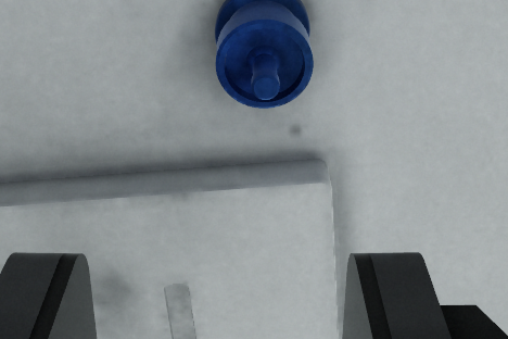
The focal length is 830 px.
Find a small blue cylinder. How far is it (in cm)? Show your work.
Location: (252, 30)
Edge pixels: (217, 47), (310, 43)
Size in the image = sqrt((310 - 217)^2 + (47 - 43)^2) = 93 px
Physical size ≈ 1.3 cm
Distance from the camera = focal length * physical size / size in the image = 830 * 1.3 / 93 = 11.6 cm
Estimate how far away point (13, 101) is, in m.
0.133
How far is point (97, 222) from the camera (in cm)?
13.3
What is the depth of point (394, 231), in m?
0.145
